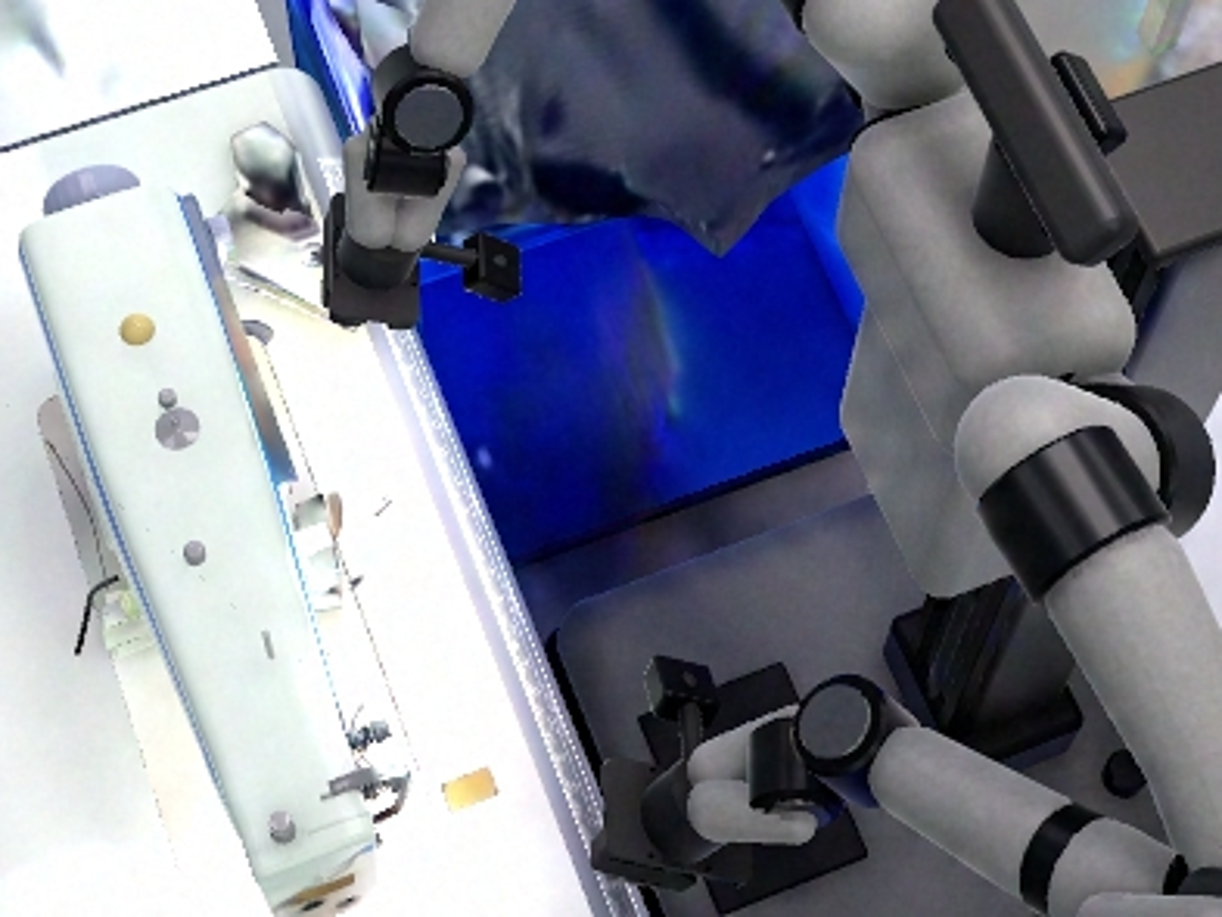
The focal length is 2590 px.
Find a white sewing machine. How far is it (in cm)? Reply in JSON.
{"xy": [206, 402], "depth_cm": 173.3}
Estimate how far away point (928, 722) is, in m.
2.380
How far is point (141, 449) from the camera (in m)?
1.714
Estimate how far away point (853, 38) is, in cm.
150.0
